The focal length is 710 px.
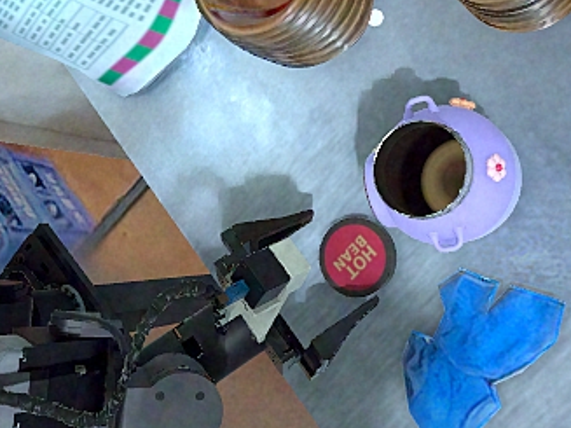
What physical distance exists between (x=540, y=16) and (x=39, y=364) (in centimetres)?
43.7

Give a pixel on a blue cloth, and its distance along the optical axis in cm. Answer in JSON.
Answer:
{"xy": [493, 350], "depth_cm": 57.5}

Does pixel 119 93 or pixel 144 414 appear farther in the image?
pixel 119 93

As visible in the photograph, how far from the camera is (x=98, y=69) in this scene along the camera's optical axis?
71.3 centimetres

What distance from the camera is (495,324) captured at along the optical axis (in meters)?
0.575

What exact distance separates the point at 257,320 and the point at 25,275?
36.4 centimetres

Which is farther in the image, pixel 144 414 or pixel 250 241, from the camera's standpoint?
pixel 250 241

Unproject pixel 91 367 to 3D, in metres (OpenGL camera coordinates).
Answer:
(-0.145, -0.115, -0.538)

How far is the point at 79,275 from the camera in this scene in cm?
79.3

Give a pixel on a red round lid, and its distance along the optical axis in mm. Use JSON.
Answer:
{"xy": [360, 252], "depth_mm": 630}

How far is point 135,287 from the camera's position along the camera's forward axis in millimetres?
886

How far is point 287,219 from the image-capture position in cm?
61.0

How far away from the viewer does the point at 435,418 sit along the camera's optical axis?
1.957ft

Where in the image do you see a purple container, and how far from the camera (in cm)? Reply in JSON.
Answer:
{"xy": [446, 154], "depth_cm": 60.1}

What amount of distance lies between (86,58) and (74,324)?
0.944 feet

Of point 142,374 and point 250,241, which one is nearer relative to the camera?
point 142,374

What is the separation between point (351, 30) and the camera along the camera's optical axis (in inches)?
23.62

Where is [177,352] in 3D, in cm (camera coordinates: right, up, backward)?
(-8.4, -10.7, -55.6)

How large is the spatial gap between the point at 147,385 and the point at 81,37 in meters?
0.361

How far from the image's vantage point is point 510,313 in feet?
1.868
